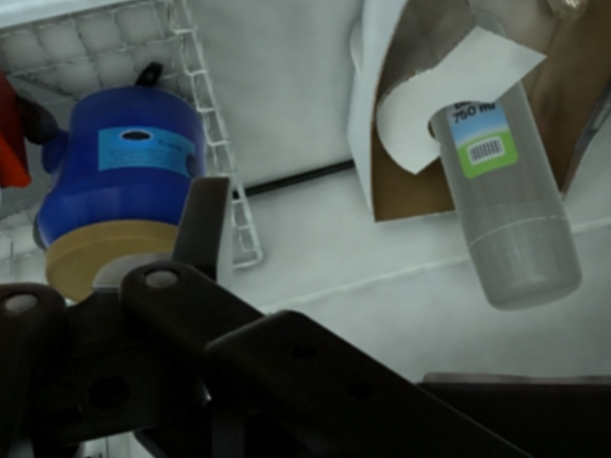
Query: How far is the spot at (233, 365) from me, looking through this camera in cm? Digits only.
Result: 9.4
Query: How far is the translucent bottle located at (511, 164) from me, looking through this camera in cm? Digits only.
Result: 72.6
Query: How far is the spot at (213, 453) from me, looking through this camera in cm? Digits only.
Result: 10.4
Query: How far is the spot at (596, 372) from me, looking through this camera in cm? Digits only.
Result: 80.0
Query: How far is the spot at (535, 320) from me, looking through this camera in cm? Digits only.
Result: 83.7
